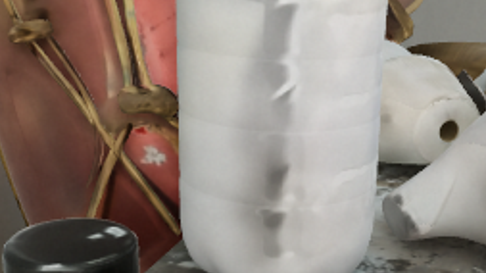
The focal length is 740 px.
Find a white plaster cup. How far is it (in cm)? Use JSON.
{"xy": [252, 83], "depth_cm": 31.0}
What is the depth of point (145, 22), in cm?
59.3
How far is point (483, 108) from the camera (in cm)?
56.1
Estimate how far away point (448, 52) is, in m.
1.243
